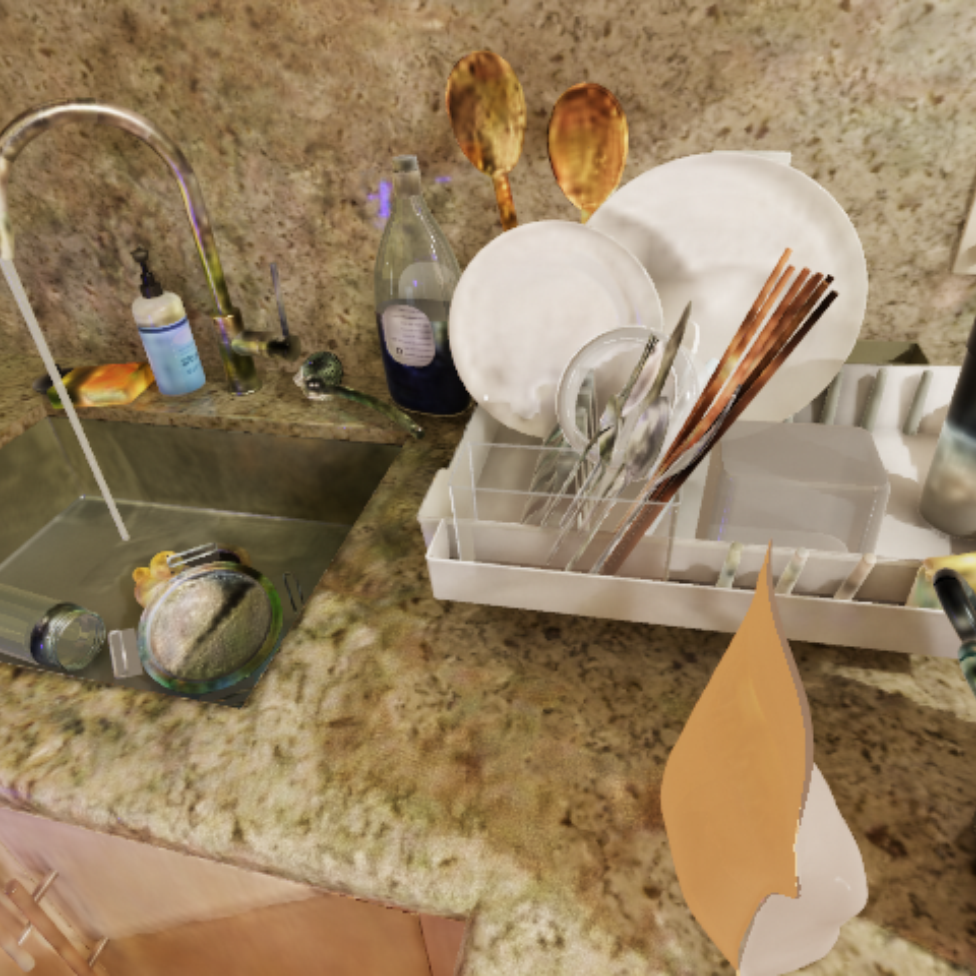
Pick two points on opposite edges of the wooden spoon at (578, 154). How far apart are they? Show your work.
True span ≈ 6.9 cm
Endpoints: (549, 154), (625, 154)
Apparent span = 625 − 549 = 76 px
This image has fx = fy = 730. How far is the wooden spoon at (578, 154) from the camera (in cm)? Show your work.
Distance = focal length × true span / apparent span = 730 × 6.9 / 76 = 66.3 cm
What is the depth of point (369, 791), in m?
0.48
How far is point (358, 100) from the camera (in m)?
0.77
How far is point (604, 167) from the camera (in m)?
0.67
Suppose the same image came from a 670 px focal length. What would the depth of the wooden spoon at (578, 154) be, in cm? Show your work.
Distance = focal length × true span / apparent span = 670 × 6.9 / 76 = 60.8 cm
